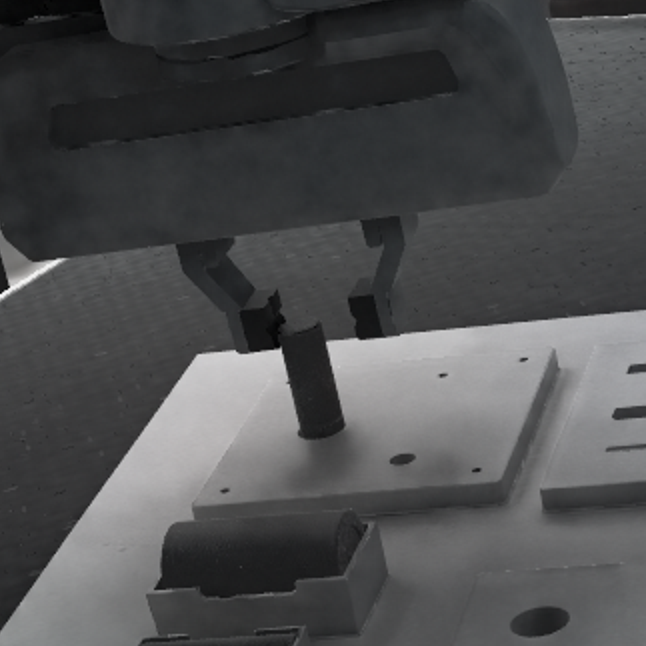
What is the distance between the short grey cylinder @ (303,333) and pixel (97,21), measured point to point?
12.6 cm
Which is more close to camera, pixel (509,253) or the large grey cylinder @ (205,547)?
the large grey cylinder @ (205,547)
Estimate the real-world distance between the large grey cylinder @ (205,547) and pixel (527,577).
10.1 cm
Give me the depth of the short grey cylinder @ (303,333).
86.3 cm
